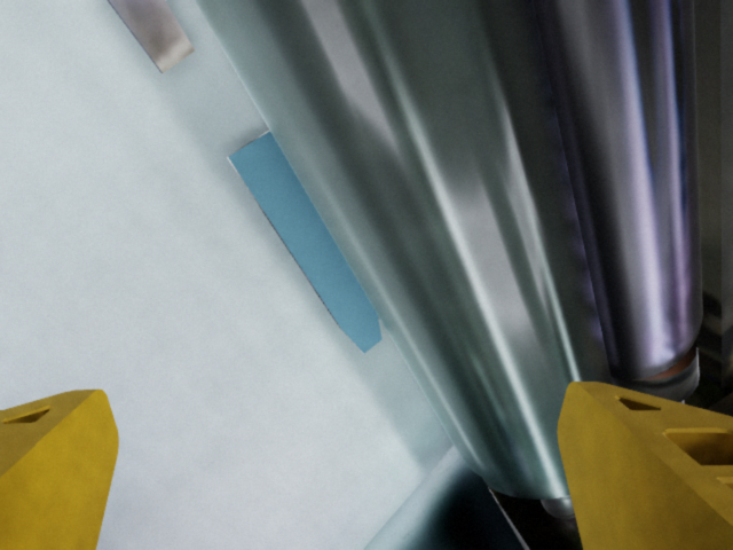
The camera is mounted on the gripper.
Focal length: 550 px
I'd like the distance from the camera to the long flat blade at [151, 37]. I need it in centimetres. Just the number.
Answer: 14.9
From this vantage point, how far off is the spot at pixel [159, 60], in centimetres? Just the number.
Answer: 15.2
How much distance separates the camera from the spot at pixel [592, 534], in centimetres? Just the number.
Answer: 8.8
